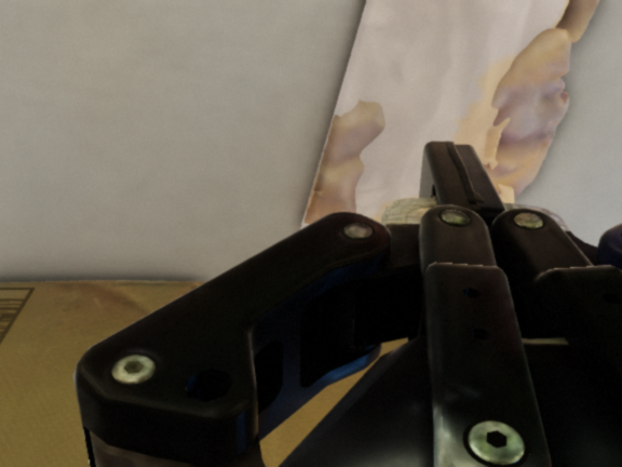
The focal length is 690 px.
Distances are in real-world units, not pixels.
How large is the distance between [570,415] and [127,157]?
0.430 metres

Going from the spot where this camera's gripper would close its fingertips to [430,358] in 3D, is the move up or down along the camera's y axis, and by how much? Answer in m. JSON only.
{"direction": "down", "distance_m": 0.029}

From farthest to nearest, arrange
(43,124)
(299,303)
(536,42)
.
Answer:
(43,124), (536,42), (299,303)

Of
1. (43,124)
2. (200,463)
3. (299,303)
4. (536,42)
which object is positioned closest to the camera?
(200,463)

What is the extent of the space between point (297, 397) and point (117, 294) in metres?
0.415

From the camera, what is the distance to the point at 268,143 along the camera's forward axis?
471mm

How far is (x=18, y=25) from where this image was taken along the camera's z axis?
432 mm

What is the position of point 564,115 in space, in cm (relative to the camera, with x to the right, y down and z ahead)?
(16.6, -7.7, 44.8)

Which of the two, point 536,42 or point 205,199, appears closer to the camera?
point 536,42

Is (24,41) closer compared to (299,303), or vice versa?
(299,303)

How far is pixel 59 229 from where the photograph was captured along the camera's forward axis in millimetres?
504

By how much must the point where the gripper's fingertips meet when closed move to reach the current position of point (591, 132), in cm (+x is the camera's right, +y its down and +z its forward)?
(16.0, -5.6, 30.0)

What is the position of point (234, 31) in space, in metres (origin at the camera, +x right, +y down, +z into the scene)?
(-0.048, -0.127, 0.434)

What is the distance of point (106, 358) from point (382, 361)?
0.037m

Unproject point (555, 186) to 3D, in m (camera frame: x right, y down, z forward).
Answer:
(0.174, -0.033, 0.487)

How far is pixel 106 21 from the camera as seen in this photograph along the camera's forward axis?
1.415 ft

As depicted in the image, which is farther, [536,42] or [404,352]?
[536,42]

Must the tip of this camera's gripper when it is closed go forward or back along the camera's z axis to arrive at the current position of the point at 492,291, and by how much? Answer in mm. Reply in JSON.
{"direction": "back", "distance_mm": 73}

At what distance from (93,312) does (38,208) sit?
0.086 metres

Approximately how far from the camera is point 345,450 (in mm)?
78

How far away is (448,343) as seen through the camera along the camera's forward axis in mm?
84

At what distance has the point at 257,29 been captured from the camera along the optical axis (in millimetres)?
434

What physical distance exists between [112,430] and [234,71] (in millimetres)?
386

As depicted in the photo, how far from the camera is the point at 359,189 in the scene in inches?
18.44

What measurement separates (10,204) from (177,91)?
0.500 feet

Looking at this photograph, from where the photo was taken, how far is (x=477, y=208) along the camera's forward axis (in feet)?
0.430

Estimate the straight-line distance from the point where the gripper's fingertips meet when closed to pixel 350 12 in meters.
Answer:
0.290
